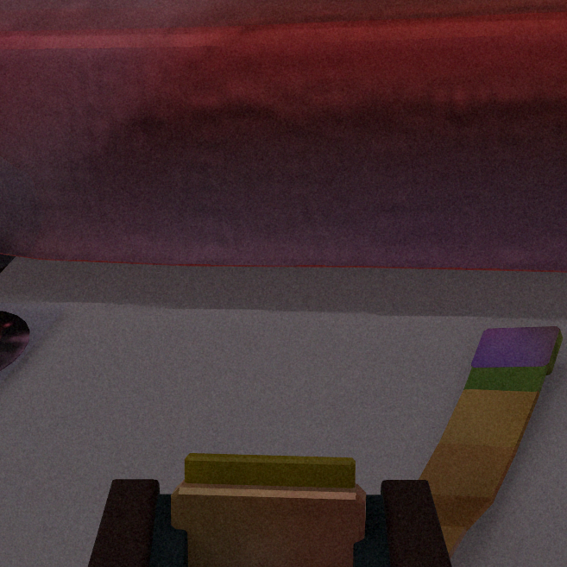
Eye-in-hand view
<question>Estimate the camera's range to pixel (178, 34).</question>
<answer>about 27.8 centimetres</answer>
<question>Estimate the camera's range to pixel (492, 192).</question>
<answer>about 26.8 centimetres</answer>
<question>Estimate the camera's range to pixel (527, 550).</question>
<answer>about 21.7 centimetres</answer>
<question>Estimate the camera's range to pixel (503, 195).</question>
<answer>about 26.7 centimetres</answer>
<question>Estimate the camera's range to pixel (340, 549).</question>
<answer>about 11.3 centimetres</answer>
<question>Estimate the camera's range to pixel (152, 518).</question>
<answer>about 11.5 centimetres</answer>
